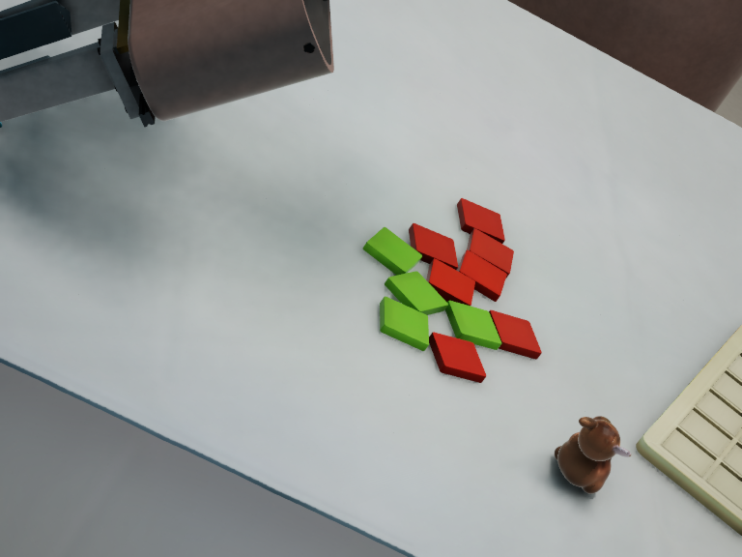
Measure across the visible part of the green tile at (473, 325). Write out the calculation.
Actual span ≈ 2.7 cm
Endpoints: (448, 318), (497, 332)
Span in pixels = √((497 − 448)² + (332 − 318)²) = 51 px
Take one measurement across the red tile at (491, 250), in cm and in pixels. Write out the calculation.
Actual span ≈ 2.8 cm
Endpoints: (469, 235), (511, 264)
Span in pixels = √((511 − 469)² + (264 − 235)²) = 51 px
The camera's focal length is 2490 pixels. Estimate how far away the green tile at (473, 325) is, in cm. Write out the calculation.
Depth = focal length × actual span ÷ span in pixels = 2490 × 2.7 ÷ 51 = 131.8 cm
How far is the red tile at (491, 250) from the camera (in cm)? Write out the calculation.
Depth = focal length × actual span ÷ span in pixels = 2490 × 2.8 ÷ 51 = 136.7 cm
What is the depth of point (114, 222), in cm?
118.4
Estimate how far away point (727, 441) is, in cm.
131.5
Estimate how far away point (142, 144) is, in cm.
125.1
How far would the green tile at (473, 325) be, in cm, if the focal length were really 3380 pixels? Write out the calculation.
Depth = focal length × actual span ÷ span in pixels = 3380 × 2.7 ÷ 51 = 178.9 cm
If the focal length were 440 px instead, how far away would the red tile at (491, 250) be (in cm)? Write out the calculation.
Depth = focal length × actual span ÷ span in pixels = 440 × 2.8 ÷ 51 = 24.2 cm
